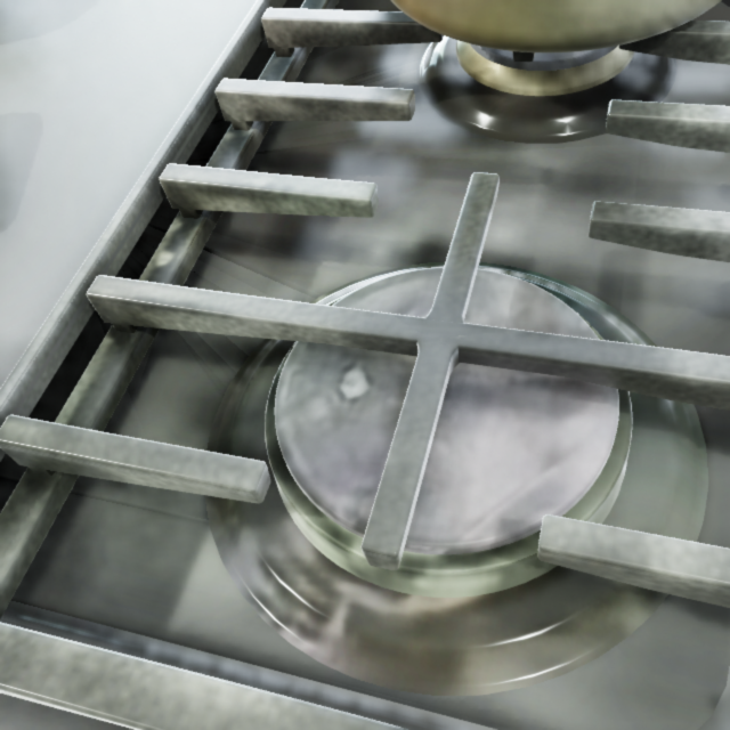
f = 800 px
Measure how far the point at 355,284 and the point at 27,83 are from each other. Give it in millimetres.
=> 184
How far does the camera sit from the point at 315,700, in millimetres?
=> 239
Depth reading at the point at 218,667, in millimetres?
=> 250
